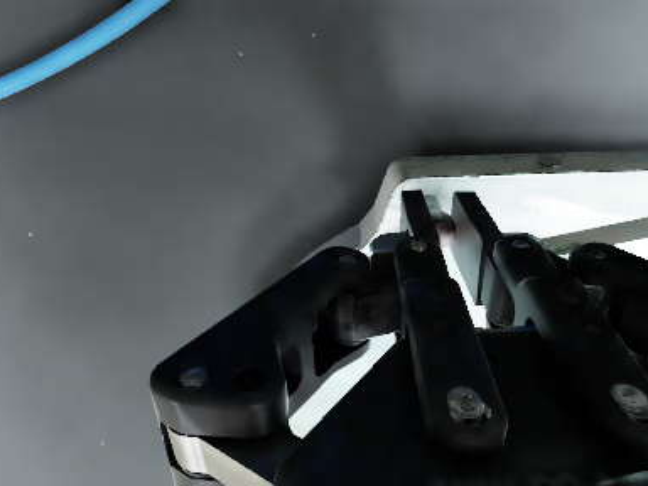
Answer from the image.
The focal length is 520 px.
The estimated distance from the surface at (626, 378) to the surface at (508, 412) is 2 centimetres.
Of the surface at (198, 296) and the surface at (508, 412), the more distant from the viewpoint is the surface at (198, 296).
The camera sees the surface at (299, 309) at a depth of 11 centimetres.
